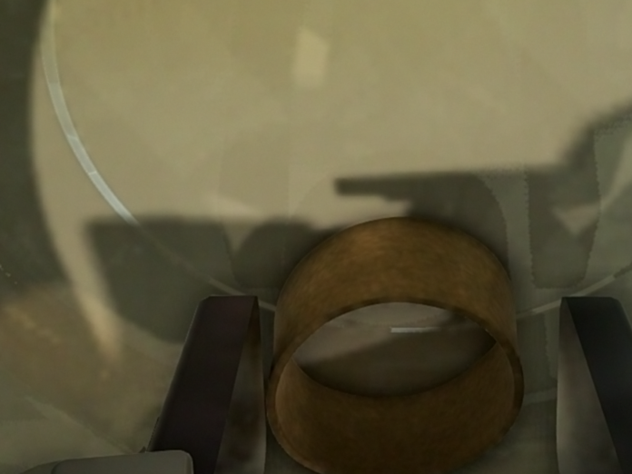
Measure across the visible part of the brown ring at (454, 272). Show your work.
Physical span ≈ 2.6 cm
Opposite edges: (271, 364), (516, 335)
Apparent span = √((516 − 271)² + (364 − 335)²) = 247 px
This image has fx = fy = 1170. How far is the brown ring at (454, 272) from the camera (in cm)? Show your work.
Depth = focal length × physical span ÷ apparent span = 1170 × 2.6 ÷ 247 = 12.3 cm
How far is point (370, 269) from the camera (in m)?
0.122
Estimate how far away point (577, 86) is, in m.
0.118
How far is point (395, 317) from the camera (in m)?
0.138
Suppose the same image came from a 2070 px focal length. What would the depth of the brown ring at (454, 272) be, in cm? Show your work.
Depth = focal length × physical span ÷ apparent span = 2070 × 2.6 ÷ 247 = 21.8 cm
